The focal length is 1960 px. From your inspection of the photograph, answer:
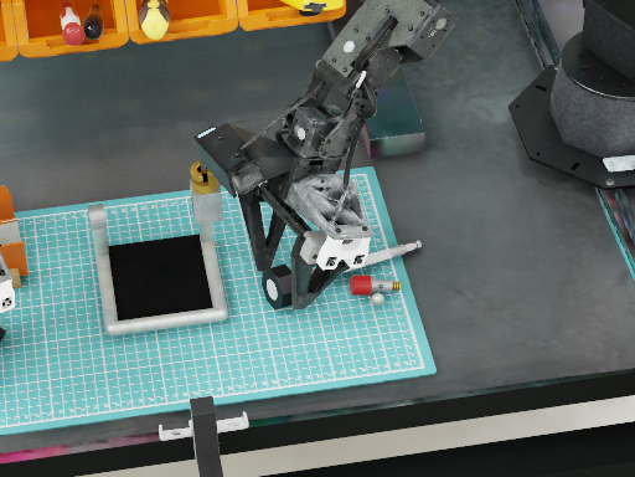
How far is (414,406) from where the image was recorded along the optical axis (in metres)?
1.72

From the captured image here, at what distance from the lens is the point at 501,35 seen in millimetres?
2131

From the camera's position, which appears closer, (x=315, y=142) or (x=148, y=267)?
(x=315, y=142)

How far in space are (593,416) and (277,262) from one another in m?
0.98

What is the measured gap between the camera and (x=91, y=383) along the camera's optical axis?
5.706ft

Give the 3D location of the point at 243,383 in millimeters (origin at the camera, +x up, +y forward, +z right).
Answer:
(-128, 1734, -65)

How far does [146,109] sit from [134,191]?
0.14 m

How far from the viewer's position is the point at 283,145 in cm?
170.7

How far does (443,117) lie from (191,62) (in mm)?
287

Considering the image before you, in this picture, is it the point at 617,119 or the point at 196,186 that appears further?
the point at 617,119

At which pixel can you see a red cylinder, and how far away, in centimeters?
(360, 288), 180.2 centimeters

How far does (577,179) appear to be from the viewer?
1.94 meters

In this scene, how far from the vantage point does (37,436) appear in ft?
5.56

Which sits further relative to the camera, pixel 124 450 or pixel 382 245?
pixel 382 245

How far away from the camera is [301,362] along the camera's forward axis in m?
1.75

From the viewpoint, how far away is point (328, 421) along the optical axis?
5.605 feet

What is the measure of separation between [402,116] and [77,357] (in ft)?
1.44

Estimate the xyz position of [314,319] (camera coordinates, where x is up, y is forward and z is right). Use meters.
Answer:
(-0.075, 1.793, -0.003)
